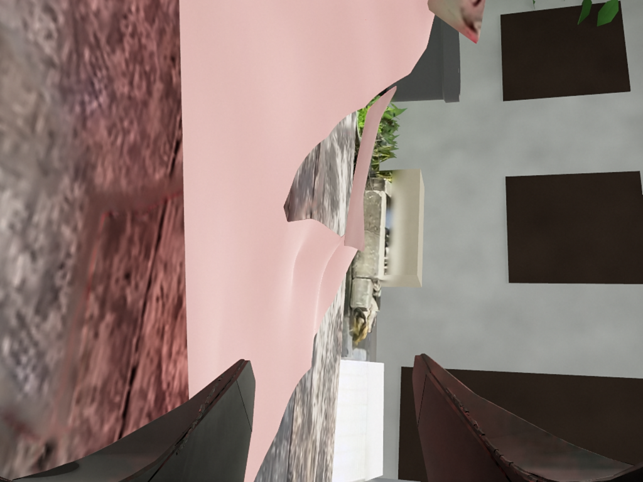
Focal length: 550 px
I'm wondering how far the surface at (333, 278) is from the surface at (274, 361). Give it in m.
0.165m.

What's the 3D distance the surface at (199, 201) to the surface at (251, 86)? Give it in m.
0.070m.

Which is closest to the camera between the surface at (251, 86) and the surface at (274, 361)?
The surface at (251, 86).

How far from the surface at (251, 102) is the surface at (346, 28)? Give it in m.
0.107m.

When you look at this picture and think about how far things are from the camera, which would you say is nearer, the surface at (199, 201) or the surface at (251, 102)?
The surface at (199, 201).

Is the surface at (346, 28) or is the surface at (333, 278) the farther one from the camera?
The surface at (333, 278).

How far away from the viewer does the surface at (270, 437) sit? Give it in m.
0.309m.

